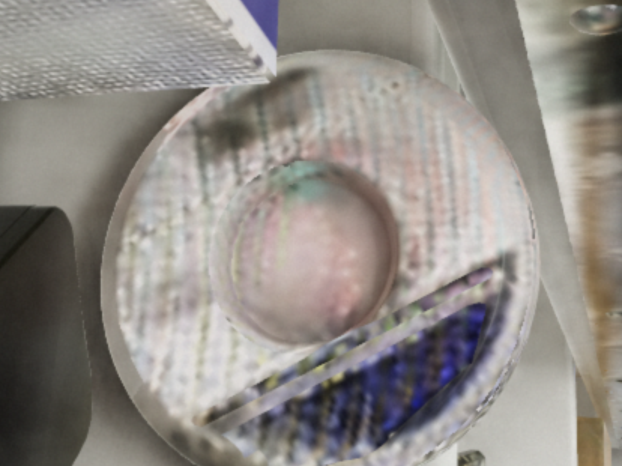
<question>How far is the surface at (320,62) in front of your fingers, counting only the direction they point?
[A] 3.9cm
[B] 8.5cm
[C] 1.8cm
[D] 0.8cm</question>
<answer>[C]</answer>
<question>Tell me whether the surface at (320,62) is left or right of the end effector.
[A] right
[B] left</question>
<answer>[B]</answer>
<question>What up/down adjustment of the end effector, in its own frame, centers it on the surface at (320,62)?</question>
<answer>1.5cm up</answer>
